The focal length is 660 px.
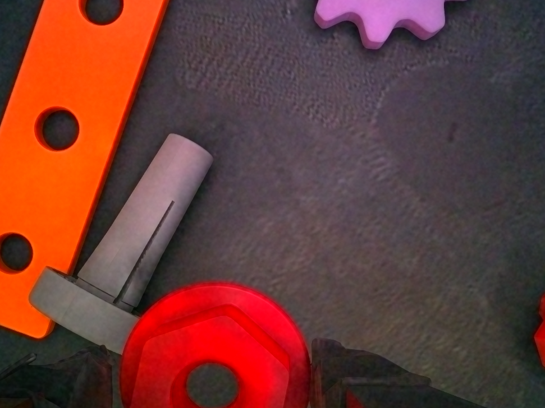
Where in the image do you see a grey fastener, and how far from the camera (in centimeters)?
(132, 234), 16.5 centimeters

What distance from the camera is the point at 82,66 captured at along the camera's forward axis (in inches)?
7.01

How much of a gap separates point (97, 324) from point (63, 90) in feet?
0.22

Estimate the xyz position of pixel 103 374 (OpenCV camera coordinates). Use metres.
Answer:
(-0.029, 0.029, 0.112)

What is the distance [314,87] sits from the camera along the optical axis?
18.5 cm

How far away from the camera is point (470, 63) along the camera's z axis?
0.606ft

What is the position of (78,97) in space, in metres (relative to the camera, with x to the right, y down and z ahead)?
(-0.052, -0.029, 0.178)

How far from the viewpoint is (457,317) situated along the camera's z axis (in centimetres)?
18.6

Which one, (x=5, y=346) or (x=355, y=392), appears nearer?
(x=355, y=392)

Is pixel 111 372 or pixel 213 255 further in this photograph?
pixel 213 255

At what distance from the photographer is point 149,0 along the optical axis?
17.8 cm

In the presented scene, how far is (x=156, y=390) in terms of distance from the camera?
4.19 inches

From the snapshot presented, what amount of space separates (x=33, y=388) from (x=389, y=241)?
0.11 m

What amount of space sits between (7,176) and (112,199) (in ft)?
0.09

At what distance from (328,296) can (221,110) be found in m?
0.06

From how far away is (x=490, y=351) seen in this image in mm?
186

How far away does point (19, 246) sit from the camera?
185 mm
